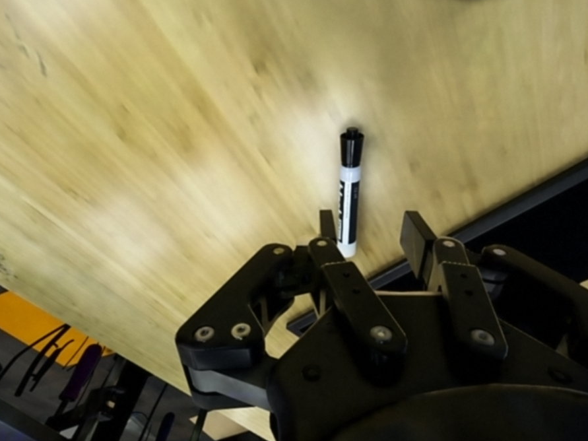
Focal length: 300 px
**Question:** 4 cm forward along the gripper axis — would that still leave it short of the marker at [347, 197]? (yes/no)
**Answer:** yes

**Question:** Sideways distance, fingertips to the marker at [347, 197]? Use cm.
**Answer:** 0.3 cm to the left

